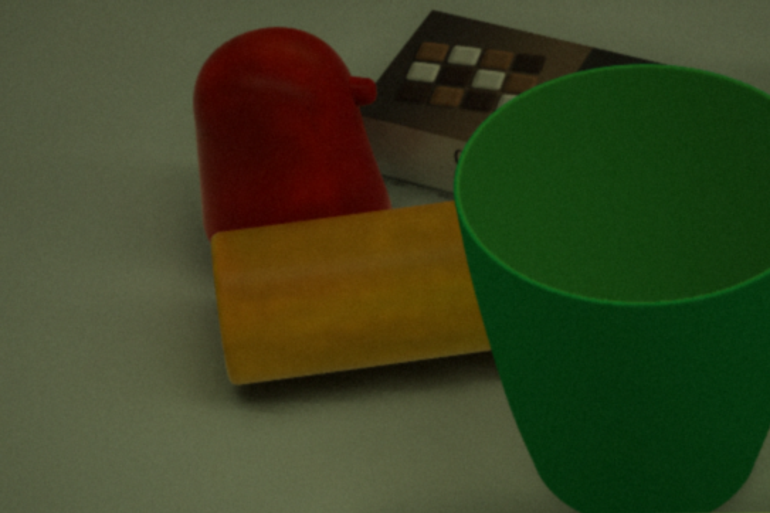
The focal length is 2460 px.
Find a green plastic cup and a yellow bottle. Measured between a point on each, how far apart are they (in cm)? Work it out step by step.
Green plastic cup: at (662, 396), depth: about 49.5 cm
Yellow bottle: at (329, 279), depth: about 55.7 cm
Offset across the image: about 7.4 cm
Depth offset = 55.7 - 49.5 = 6.2 cm
Total distance = sqrt(offset across the image^2 + depth offset^2) = sqrt(7.4^2 + 6.2^2) = 9.7 cm
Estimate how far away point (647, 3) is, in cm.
68.4
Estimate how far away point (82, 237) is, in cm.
62.3
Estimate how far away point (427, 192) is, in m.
0.629
